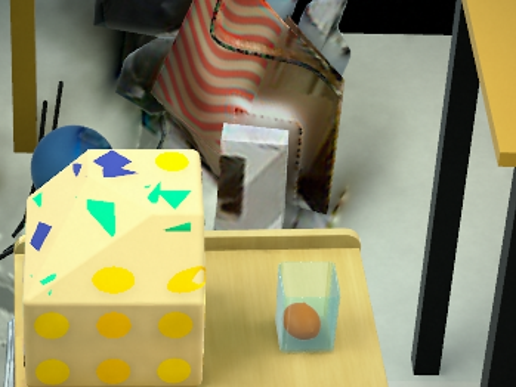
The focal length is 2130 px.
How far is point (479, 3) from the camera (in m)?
2.94
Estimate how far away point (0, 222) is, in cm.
401.0
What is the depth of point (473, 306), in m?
3.87
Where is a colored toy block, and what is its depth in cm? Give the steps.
Position in the image: (92, 330)
Endpoints: (23, 268), (205, 268)
Span in the image = 205 - 23 = 182 px
Real span ~ 18.3 cm
Distance from the camera = focal length * real span / span in the image = 2130 * 18.3 / 182 = 214.2 cm
